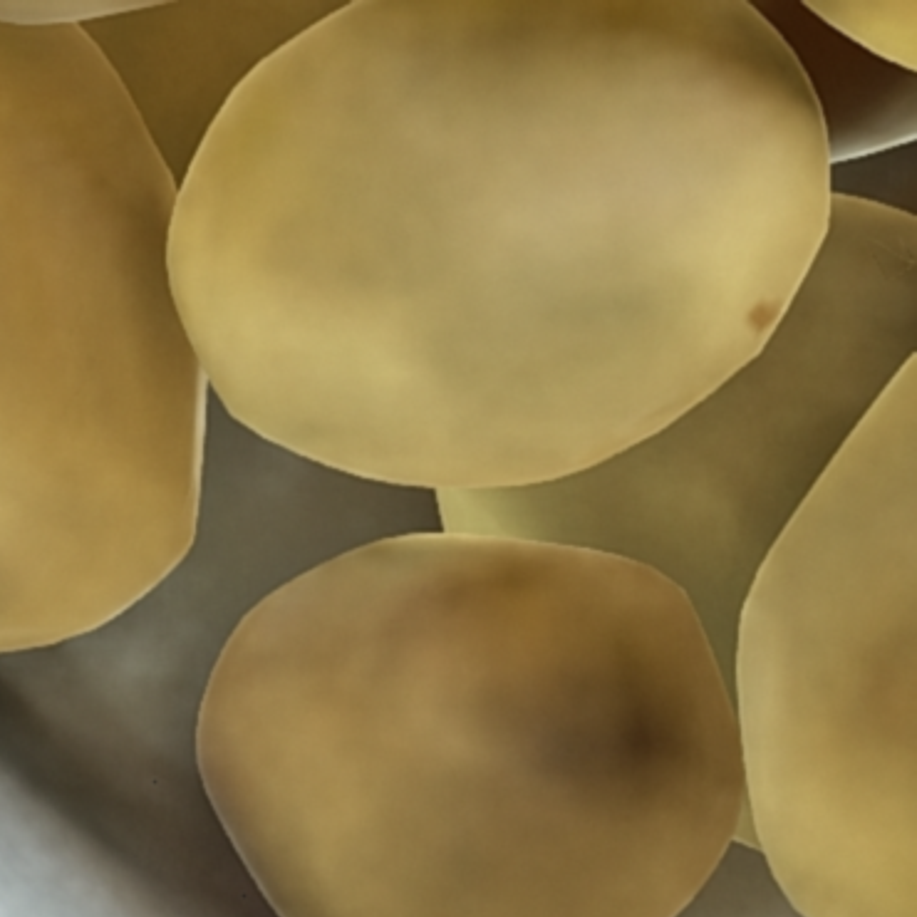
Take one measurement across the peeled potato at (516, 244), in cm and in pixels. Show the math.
Actual span: about 5.1 cm
Opposite edges: (166, 244), (820, 244)
Apparent span = 820 - 166 = 654 px
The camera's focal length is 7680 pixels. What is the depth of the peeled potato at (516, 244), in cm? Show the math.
Depth = focal length * actual span / apparent span = 7680 * 5.1 / 654 = 59.9 cm
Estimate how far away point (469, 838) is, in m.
0.597
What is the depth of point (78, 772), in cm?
62.7
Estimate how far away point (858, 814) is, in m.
0.581
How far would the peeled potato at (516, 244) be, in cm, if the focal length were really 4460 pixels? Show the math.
Depth = focal length * actual span / apparent span = 4460 * 5.1 / 654 = 34.8 cm
